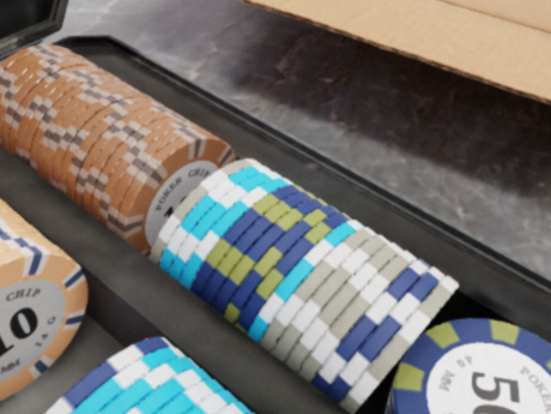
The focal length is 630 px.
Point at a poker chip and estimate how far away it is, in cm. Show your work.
Position in the image: (302, 269)
Edges: (248, 335), (355, 219)
Size in pixels = sqrt((355 - 248)^2 + (335 - 219)^2) = 158 px
Real size: about 3.4 cm
Distance = focal length * real size / size in pixels = 630 * 3.4 / 158 = 13.6 cm
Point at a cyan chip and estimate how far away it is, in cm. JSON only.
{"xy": [153, 407], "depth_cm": 10.4}
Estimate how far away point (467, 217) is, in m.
0.229
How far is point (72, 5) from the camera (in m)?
0.337
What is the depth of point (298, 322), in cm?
12.3
